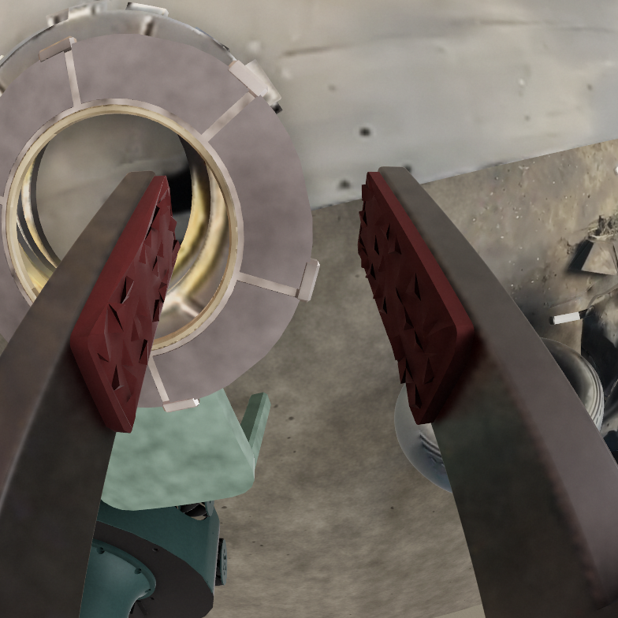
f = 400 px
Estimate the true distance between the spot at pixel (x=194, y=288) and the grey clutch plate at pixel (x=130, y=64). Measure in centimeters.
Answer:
Approx. 5.6 centimeters.
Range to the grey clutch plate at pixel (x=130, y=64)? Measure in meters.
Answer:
Approx. 0.071 meters.
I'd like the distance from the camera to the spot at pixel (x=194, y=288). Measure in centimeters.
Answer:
Approx. 9.6 centimeters.
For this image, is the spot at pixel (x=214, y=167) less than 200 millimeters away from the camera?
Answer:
Yep.
